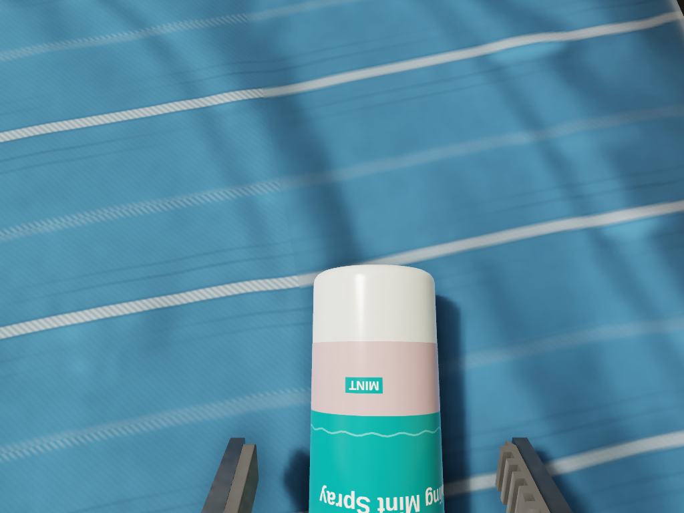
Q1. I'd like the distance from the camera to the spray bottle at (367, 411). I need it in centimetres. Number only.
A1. 10.4

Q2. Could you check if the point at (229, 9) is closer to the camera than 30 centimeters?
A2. Yes

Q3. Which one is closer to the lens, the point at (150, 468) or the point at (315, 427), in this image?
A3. point at (315, 427)

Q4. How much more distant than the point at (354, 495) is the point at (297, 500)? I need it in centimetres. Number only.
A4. 2.9

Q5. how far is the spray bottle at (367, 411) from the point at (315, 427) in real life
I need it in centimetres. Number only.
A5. 1.6

